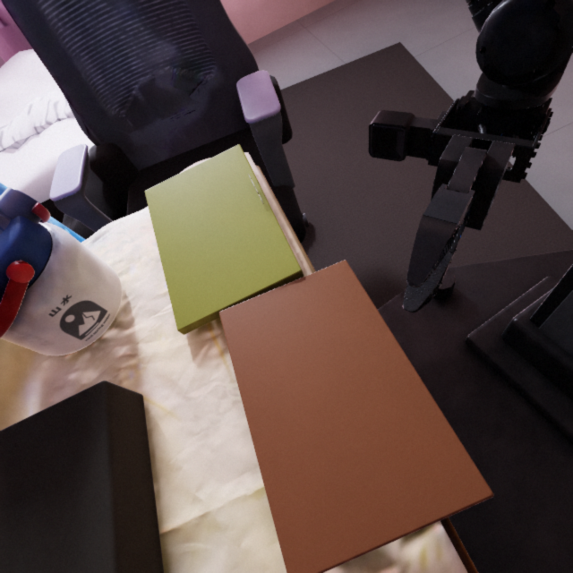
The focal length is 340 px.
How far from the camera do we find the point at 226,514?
0.246 m

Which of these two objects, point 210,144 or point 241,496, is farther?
point 210,144

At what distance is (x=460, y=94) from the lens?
1.480 metres

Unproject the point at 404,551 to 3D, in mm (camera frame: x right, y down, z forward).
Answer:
(70, 157, 203)

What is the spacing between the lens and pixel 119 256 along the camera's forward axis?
413mm

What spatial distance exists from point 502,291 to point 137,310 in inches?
28.24

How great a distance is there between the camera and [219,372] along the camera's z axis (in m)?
0.307

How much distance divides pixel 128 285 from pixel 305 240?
96.4 centimetres

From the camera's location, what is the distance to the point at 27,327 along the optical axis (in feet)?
0.961

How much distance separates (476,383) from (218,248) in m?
0.575

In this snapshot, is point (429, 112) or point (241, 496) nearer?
point (241, 496)

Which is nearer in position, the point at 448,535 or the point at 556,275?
the point at 448,535

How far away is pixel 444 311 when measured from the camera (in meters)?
0.740

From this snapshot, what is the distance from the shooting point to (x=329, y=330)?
0.280m

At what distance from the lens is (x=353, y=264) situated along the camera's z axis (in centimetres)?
119.3

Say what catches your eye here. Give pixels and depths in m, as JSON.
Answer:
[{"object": "white jar", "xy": [73, 304], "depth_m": 0.311}, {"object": "green book", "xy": [239, 246], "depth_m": 0.347}]

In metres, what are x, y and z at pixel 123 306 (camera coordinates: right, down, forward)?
(-0.178, 0.022, 0.373)

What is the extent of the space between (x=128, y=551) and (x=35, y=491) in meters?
0.082
